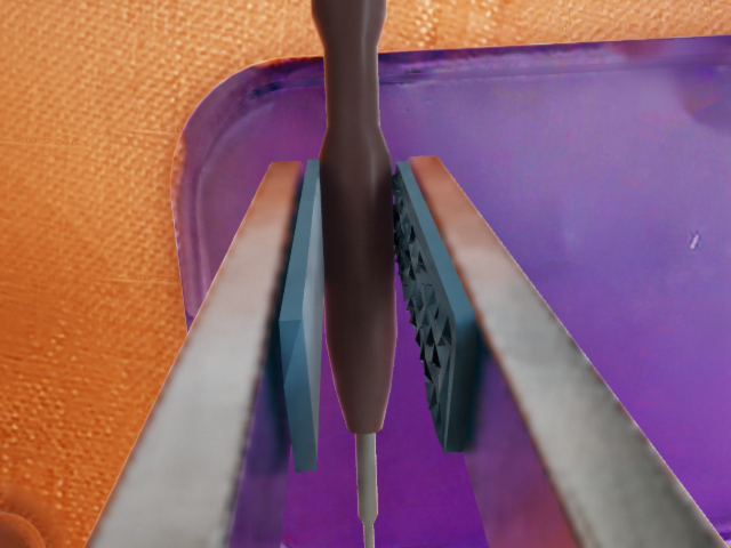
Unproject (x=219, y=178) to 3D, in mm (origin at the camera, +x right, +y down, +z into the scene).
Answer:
(-39, -26, 132)

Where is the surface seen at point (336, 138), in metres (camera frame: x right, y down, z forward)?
(-0.005, -0.024, 0.087)

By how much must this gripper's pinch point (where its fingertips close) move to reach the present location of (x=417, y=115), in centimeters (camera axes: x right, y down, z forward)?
(1.6, -3.0, 3.7)

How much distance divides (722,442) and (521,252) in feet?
0.266

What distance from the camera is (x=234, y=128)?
5.15 inches

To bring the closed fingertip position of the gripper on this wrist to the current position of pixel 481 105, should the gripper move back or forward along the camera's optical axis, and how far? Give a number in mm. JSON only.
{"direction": "forward", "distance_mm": 37}

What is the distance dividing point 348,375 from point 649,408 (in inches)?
3.93

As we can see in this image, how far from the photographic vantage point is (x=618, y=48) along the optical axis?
0.129m

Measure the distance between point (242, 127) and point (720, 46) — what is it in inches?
5.04

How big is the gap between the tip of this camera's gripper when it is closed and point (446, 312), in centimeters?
4.9

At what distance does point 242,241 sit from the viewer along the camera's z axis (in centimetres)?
6.0

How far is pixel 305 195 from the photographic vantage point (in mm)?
73

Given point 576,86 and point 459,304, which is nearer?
point 459,304

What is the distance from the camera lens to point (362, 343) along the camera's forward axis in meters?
0.088

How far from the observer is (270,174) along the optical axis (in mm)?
83

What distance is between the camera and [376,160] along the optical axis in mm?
87

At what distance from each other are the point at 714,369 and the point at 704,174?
55 millimetres

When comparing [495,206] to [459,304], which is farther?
[495,206]

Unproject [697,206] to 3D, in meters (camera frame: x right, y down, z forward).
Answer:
(0.092, -0.019, 0.137)

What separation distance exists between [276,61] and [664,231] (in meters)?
0.115

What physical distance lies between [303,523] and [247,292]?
11.3 cm

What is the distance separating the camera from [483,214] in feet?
0.442

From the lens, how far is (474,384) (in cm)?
4.7

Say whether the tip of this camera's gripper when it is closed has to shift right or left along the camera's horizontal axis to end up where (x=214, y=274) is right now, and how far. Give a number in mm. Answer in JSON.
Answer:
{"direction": "left", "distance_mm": 39}

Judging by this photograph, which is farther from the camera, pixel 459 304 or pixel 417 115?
pixel 417 115
